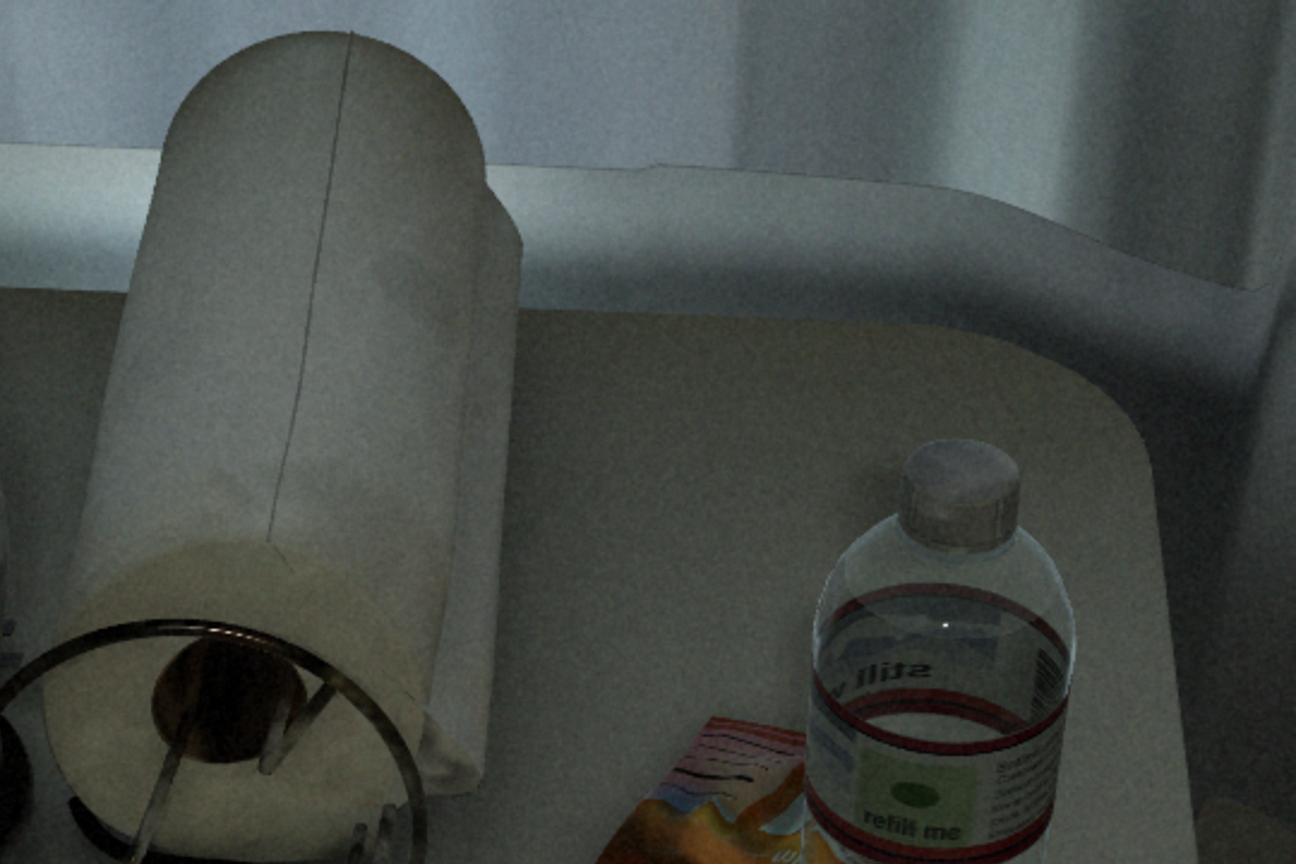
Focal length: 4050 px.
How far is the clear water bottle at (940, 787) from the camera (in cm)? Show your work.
Real size ≈ 6.2 cm
Edge pixels: (804, 769), (1053, 803)
Size in pixels = √((1053 - 804)² + (803 - 769)²) = 251 px
Distance = focal length · real size / size in pixels = 4050 · 6.2 / 251 = 100.0 cm
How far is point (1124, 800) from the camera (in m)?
1.17
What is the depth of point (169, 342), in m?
1.19
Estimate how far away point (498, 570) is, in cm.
120.5
